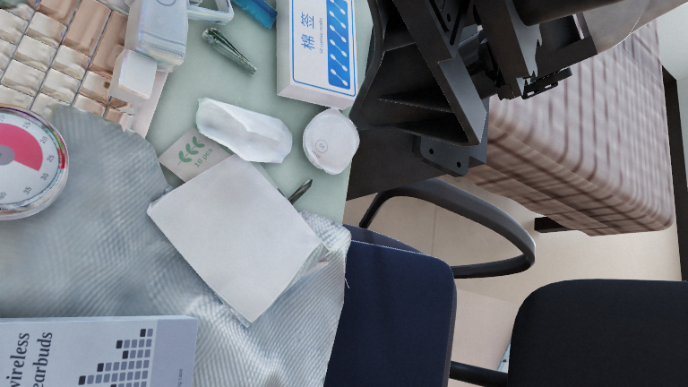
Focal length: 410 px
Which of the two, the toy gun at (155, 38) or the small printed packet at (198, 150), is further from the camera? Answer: The small printed packet.
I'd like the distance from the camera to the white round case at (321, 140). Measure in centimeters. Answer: 38.1 centimetres.
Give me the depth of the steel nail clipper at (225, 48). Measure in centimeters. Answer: 35.7 centimetres.
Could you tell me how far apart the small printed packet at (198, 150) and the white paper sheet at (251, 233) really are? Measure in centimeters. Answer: 8.0 centimetres.
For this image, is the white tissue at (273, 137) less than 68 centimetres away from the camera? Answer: Yes.
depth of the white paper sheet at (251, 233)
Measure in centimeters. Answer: 34.4 centimetres.
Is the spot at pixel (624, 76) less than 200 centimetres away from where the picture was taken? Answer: Yes.
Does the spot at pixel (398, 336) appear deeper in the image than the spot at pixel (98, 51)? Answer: Yes.
